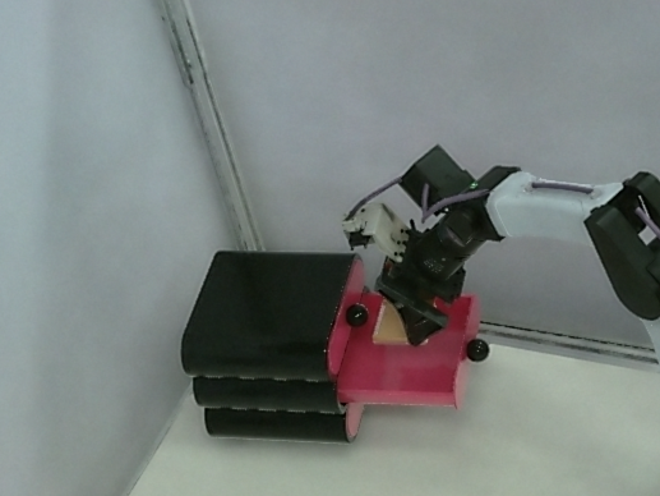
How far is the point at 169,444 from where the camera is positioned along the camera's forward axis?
2224mm

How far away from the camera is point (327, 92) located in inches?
85.20

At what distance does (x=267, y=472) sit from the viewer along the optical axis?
2154mm

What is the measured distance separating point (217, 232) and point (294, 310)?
332 mm

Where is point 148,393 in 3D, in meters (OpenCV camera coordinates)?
(-0.244, 0.195, 2.274)

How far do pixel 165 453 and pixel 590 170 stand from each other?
66.6 centimetres

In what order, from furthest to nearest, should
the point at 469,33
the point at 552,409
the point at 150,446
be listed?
the point at 150,446
the point at 552,409
the point at 469,33

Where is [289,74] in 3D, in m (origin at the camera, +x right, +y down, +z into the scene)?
(-0.053, -0.224, 2.169)

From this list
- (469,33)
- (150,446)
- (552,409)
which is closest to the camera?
(469,33)

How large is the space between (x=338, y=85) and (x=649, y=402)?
56.3cm

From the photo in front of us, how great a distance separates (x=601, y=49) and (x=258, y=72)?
48.1cm

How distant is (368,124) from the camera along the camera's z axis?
2175 mm

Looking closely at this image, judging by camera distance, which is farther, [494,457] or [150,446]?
[150,446]

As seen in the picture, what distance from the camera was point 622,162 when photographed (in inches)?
80.54

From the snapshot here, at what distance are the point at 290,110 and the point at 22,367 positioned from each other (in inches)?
19.60

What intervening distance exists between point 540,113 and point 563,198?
0.980ft

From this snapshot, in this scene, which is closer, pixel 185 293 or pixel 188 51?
pixel 188 51

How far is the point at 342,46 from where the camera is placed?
2.096 metres

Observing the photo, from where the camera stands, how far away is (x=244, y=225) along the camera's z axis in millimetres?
2377

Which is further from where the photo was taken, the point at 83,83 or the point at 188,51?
the point at 188,51

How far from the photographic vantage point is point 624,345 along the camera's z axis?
2261 mm

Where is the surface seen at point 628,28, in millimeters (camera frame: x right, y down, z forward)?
(341, -250, 1898)

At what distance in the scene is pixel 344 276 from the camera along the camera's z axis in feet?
6.932
